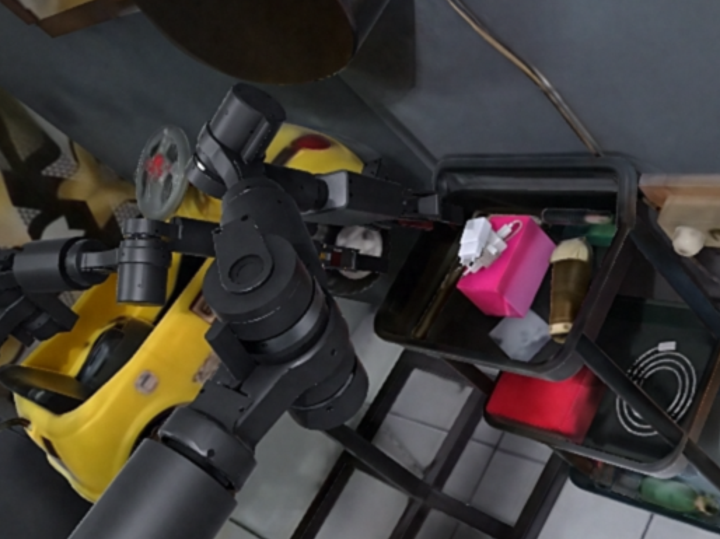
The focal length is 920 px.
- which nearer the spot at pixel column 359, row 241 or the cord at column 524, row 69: cord at column 524, row 69
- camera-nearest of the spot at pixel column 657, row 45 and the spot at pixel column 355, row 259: spot at pixel column 657, row 45
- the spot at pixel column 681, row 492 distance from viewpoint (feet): 5.0
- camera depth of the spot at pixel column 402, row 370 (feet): 7.4
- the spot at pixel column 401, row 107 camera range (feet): 4.5
